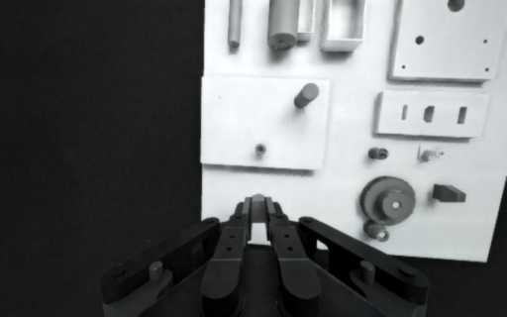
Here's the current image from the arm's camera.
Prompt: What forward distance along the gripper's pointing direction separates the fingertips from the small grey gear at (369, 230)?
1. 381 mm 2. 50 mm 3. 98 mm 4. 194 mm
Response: 2

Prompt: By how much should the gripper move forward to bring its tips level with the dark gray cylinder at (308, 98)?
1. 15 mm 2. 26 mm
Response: 1

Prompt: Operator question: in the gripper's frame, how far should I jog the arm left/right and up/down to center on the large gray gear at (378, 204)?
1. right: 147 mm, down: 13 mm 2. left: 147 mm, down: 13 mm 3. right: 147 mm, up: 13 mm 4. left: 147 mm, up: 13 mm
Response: 1

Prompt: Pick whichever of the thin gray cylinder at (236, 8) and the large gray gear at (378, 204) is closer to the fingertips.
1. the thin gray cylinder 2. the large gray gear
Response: 2

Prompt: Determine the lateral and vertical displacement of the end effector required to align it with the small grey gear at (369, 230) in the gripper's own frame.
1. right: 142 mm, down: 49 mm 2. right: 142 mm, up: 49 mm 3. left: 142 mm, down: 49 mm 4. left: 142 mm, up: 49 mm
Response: 1

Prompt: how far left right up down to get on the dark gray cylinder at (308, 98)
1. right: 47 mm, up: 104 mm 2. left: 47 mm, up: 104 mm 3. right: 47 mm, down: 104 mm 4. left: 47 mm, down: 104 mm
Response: 1

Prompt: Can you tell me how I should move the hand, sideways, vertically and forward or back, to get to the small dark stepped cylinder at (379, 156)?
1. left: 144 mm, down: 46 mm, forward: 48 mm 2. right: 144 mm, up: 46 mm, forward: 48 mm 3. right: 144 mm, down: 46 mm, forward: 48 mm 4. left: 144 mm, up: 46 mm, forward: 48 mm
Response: 2

